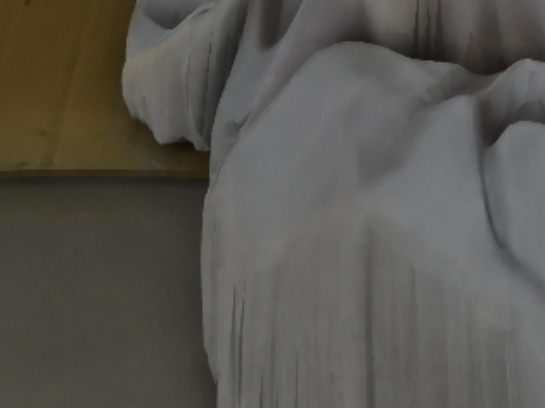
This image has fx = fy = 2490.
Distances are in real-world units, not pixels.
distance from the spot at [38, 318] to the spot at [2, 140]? That's roughly 2.6 inches.
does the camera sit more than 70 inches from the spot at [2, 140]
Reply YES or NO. NO.
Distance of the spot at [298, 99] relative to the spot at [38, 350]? I'd say 4.7 inches.
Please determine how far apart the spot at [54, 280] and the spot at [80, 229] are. Just about 0.8 inches.
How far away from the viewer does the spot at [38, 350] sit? About 30.7 inches from the camera.
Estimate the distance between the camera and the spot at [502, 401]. About 27.6 inches from the camera.
